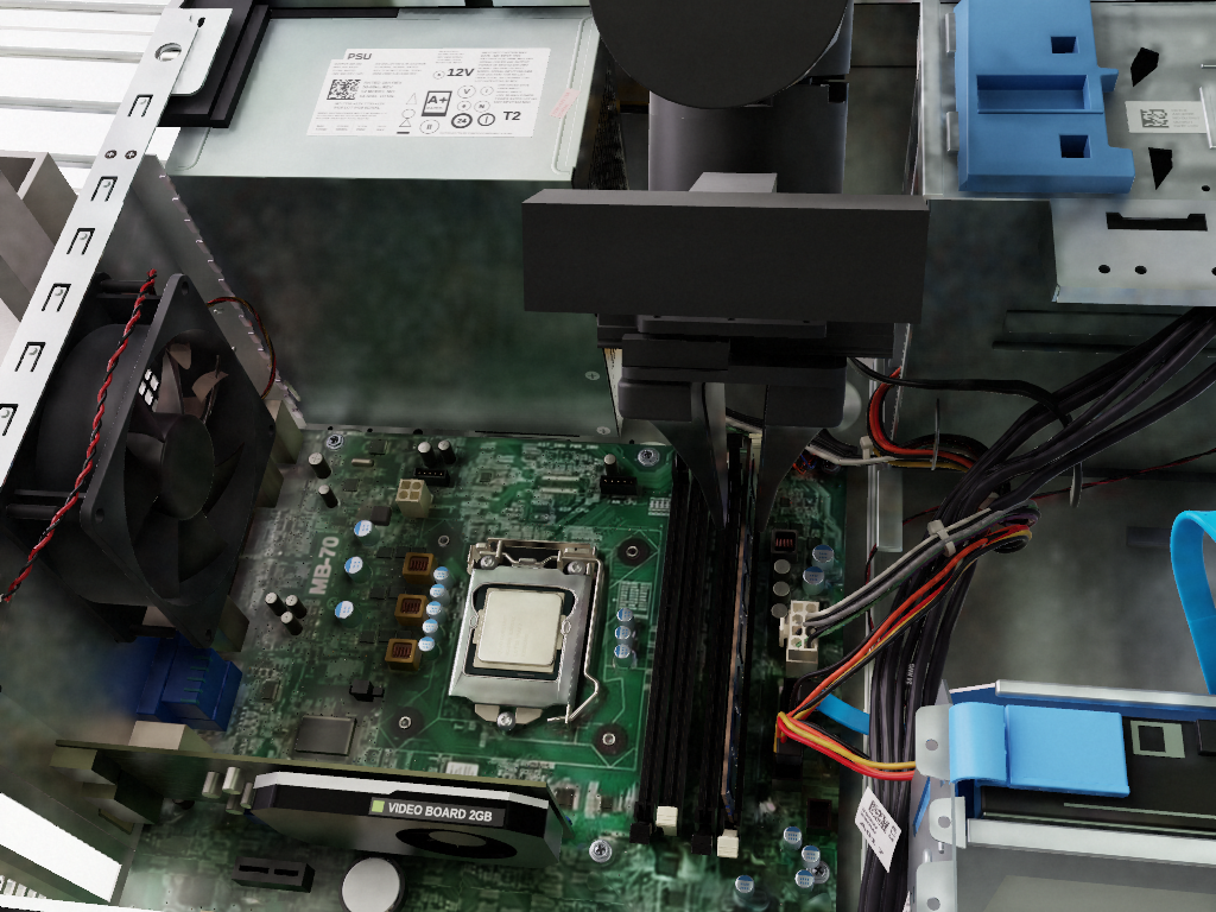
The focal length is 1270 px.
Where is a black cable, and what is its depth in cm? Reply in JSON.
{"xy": [1045, 394], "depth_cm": 40.9}
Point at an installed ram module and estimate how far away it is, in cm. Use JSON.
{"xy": [747, 548], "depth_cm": 45.2}
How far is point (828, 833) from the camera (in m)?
0.42
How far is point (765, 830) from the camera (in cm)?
42.7
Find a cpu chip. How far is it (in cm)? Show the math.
Location: (511, 644)
Endpoints: (477, 626), (563, 638)
Span in pixels = √((563 - 477)² + (638 - 626)²) = 87 px
True span ≈ 3.3 cm
Depth = focal length · true span / span in pixels = 1270 · 3.3 / 87 = 48.2 cm
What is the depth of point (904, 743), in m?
0.39
